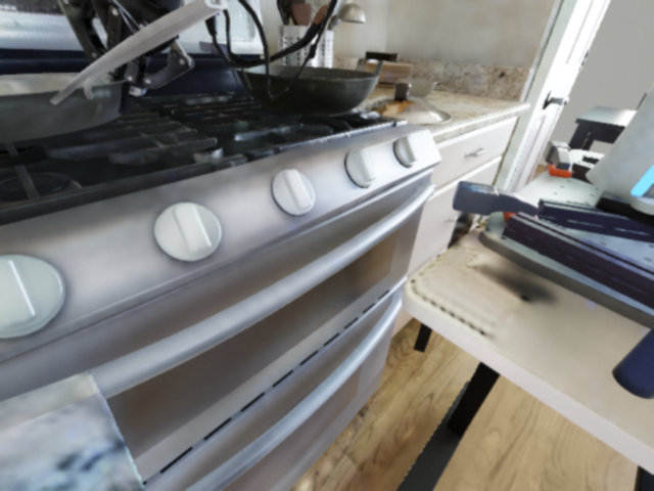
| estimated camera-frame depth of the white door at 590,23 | 1200 millimeters |
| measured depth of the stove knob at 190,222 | 274 millimeters |
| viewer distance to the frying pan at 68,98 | 297 millimeters |
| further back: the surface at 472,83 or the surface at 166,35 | the surface at 472,83 |
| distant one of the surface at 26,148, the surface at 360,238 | the surface at 26,148 |
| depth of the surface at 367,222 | 497 millimeters |
